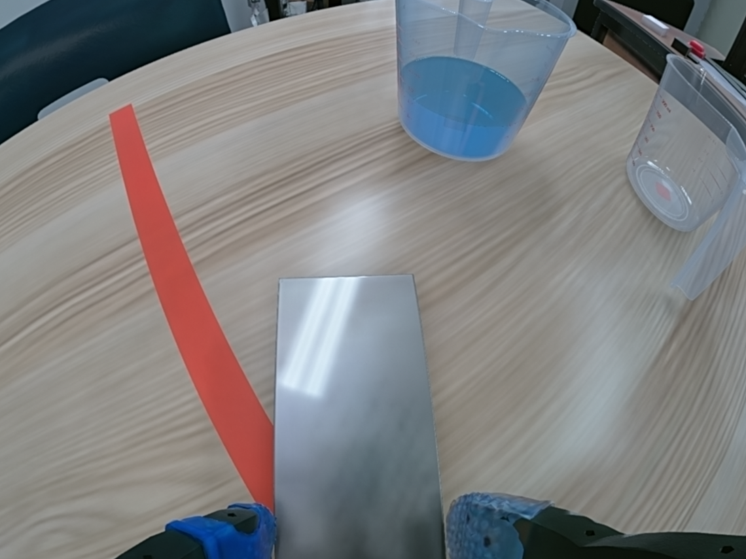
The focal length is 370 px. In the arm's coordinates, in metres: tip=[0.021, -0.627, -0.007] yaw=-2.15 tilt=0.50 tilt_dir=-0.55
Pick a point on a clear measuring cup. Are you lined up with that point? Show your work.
Clear measuring cup: at (461, 40)
Going straight down, the gripper lands at: (353, 499)
Gap right in the picture ~ 0.047 m
Gap up in the picture ~ 0.154 m
Picture right, in the arm's axes = (cos(yaw), sin(yaw)) = (cos(-2.15), sin(-2.15)) = (-0.547, -0.837)
Picture up, in the arm's axes = (-sin(yaw), cos(yaw)) = (0.837, -0.547)
Move = gap right * picture right + gap up * picture up = 0.047 * (-0.547, -0.837) + 0.154 * (0.837, -0.547) = (0.103, -0.124) m
New position = tip + move = (0.021, -0.627) + (0.103, -0.124) = (0.124, -0.751) m
Distance to move = sqrt(0.103**2 + (-0.124)**2) = 0.161 m
Lined up (within 0.02 m)? 0.161 >= 0.02, so no
